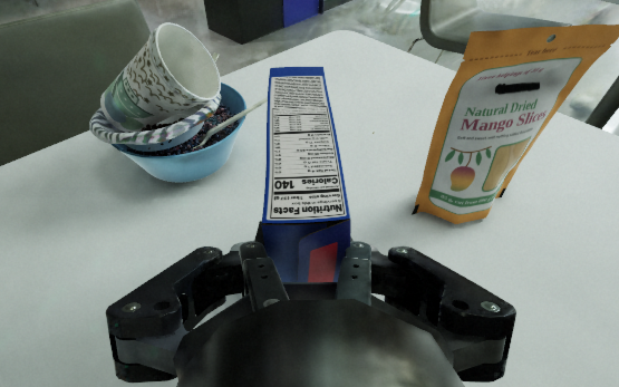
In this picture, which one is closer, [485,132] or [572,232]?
[485,132]

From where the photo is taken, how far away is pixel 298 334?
0.07 m

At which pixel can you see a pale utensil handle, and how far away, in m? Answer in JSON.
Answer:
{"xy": [209, 133], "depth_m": 0.429}

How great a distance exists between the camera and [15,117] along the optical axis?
0.63m

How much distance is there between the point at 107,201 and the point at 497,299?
42.9 centimetres

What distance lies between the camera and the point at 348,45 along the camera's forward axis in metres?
0.74

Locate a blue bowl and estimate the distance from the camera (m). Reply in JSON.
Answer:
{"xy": [218, 157], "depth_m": 0.426}

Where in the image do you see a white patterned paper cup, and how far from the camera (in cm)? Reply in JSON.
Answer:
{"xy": [137, 108], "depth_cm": 38.2}

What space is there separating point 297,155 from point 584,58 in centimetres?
30.1

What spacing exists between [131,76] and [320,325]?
38.3 cm

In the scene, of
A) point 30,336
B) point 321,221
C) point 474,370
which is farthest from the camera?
point 30,336

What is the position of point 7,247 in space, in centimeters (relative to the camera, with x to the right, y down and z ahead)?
(-33.1, 5.9, 36.5)

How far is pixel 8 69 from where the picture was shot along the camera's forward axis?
0.60 meters

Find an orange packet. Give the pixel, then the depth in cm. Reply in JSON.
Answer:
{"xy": [487, 85], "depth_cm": 31.5}

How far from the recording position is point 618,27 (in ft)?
0.98

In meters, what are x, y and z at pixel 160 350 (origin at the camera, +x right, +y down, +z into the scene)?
(-0.047, 0.050, 0.108)

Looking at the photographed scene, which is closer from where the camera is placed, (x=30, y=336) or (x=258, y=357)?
(x=258, y=357)

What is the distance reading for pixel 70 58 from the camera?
2.142 ft

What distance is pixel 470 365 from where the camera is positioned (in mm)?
116

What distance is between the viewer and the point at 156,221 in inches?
15.69

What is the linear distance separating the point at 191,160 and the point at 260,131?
0.15m
